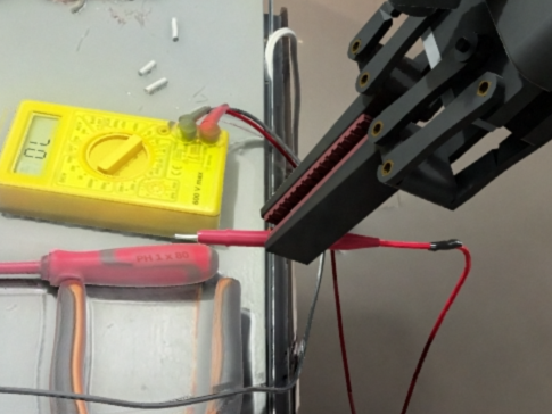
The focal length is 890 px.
The red multimeter probe at pixel (235,234) has a depth from the camera of 0.383 m.
The yellow multimeter at pixel (130,185) has a depth from the camera of 0.491 m.
Point (386,172) has a depth from the camera of 0.315 m.
The red screwdriver at pixel (114,265) has a depth from the camera of 0.456 m.
Point (153,30) has a depth from the camera of 0.625 m.
Point (384,31) has a depth from the camera of 0.347 m.
Judging by eye, point (51,365) is 0.419 m from the camera.
